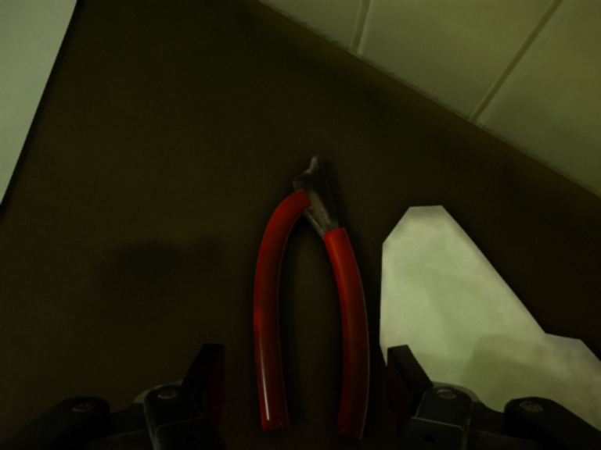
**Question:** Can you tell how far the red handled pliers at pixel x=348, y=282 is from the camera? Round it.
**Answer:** around 9 inches

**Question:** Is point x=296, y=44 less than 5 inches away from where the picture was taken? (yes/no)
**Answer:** no

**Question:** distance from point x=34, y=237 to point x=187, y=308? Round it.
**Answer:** around 3 inches

